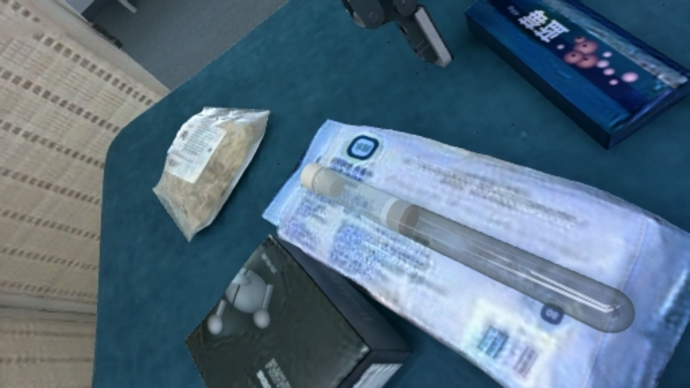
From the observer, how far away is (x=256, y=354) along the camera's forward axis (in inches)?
9.03

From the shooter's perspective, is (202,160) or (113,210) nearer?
(202,160)

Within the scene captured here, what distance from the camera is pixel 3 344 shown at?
1.925 feet

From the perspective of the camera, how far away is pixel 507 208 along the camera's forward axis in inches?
8.29

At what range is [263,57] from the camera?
47.2 centimetres

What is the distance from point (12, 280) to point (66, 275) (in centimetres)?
7.7

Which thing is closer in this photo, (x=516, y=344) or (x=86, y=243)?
(x=516, y=344)

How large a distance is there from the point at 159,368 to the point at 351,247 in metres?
0.258

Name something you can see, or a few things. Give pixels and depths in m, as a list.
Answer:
- dark blue long box [628, 84]: 0.237 m
- clear test tube [422, 228]: 0.208 m

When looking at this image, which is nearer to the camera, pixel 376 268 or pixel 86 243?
pixel 376 268

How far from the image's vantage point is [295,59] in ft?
1.442

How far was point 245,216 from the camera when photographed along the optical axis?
1.266 feet

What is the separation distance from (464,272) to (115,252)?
1.454 ft

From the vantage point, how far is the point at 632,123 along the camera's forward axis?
0.232 m

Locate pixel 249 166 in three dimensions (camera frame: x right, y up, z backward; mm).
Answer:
(-104, 30, -410)

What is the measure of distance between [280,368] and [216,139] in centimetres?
25.9

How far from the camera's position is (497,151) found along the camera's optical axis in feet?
0.936

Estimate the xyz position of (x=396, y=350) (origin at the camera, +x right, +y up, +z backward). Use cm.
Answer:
(3.2, -9.8, -23.2)
